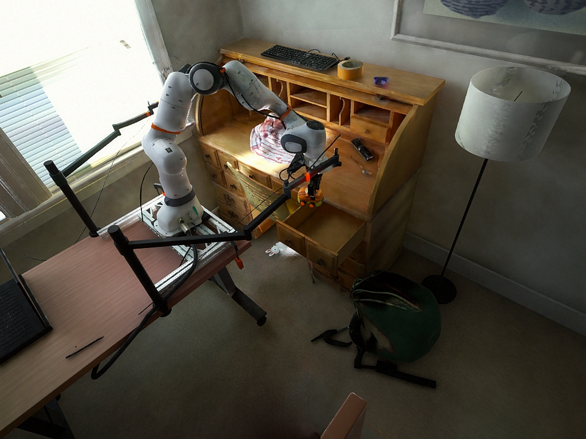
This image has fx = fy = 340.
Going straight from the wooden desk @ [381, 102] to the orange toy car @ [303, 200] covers 0.55 m.
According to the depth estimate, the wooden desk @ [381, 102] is 1.50 m from the camera.
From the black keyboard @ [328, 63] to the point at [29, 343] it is 1.69 m.
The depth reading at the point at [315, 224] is 1.75 m.
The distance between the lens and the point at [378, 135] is 1.65 m.
